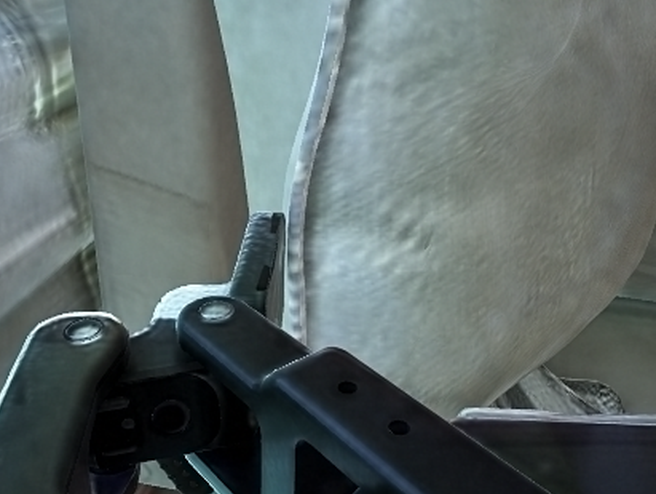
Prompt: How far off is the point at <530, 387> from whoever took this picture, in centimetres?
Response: 68.3 centimetres

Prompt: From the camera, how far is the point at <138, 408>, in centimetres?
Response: 11.1 centimetres

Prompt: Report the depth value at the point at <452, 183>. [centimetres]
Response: 31.1 centimetres

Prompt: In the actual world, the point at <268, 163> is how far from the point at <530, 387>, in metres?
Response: 0.344 metres

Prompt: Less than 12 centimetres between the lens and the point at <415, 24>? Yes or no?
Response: no

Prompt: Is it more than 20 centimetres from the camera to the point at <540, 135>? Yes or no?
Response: yes

